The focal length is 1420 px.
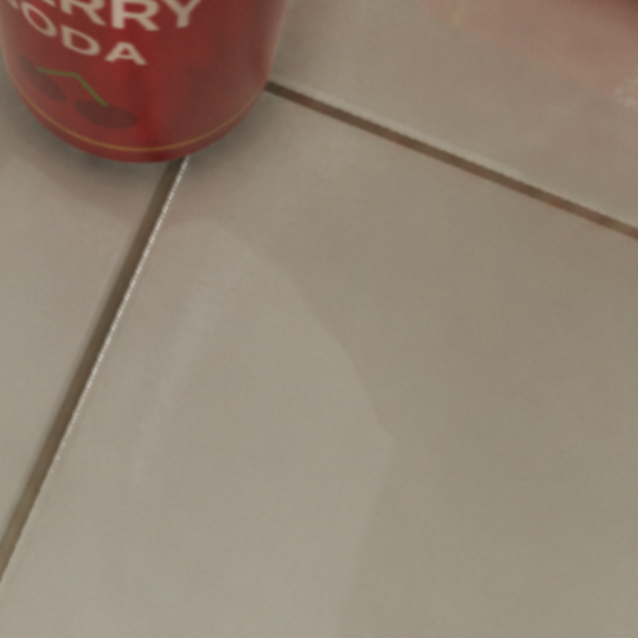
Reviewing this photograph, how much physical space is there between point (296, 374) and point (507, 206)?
0.07 metres

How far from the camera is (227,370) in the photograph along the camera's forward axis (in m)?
0.33

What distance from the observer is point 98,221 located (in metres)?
0.34

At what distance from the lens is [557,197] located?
0.35 m

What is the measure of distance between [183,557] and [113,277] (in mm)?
67

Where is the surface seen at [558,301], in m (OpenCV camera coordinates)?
(0.058, -0.004, 0.347)

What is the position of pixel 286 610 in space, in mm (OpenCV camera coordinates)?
(-7, 65, 322)

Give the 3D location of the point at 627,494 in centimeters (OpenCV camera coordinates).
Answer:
(7.2, 4.1, 33.8)

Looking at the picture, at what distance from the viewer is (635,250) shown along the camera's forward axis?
35.3cm

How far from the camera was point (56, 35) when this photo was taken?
0.27 meters

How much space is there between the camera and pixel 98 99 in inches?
11.67

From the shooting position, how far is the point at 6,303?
0.33 m

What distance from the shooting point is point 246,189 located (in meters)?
0.34

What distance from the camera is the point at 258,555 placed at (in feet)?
1.06
